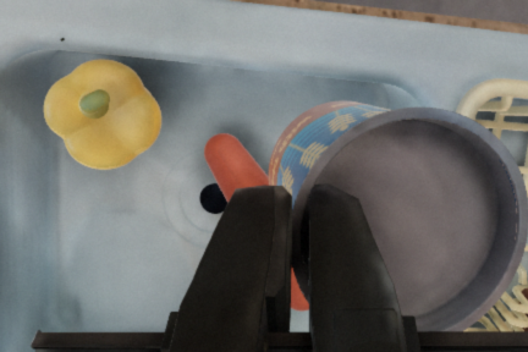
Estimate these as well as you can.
[INFO] sideways alignment to the yellow bell pepper (centimetres; positive means right): -9.2
[INFO] the yellow dish rack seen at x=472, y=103 lateral offset relative to the gripper (centimetres; count right as positive): +7.9
[INFO] gripper approach distance the yellow bell pepper (centimetres): 9.5
